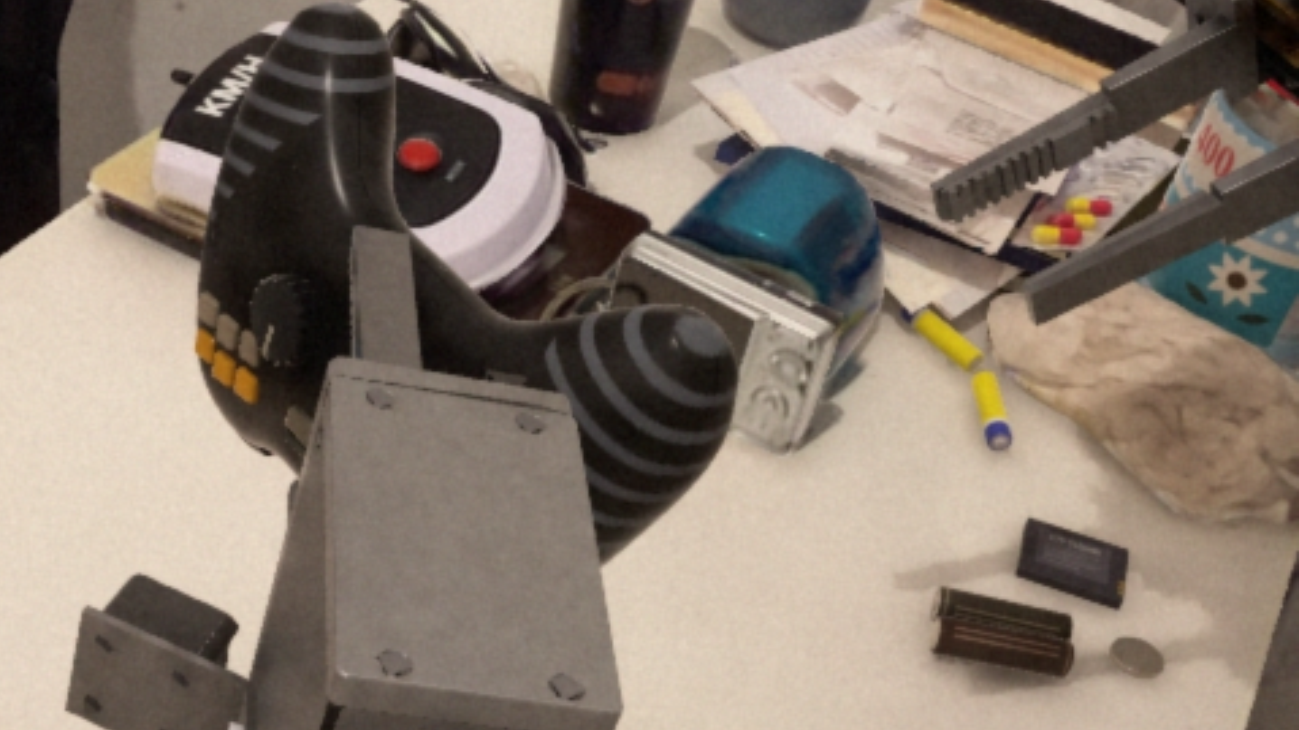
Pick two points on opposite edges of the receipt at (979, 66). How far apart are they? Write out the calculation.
True size ≈ 6.7 cm
Opposite edges: (917, 54), (1057, 82)
Size in pixels = sqrt((1057 - 917)^2 + (82 - 54)^2) = 143 px
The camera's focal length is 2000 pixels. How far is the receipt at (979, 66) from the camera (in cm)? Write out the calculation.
Depth = focal length * true size / size in pixels = 2000 * 6.7 / 143 = 93.7 cm
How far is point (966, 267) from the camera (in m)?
0.89
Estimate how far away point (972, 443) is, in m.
0.82
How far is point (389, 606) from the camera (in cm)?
29.3
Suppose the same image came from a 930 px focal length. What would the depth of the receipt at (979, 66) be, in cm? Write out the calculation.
Depth = focal length * true size / size in pixels = 930 * 6.7 / 143 = 43.6 cm
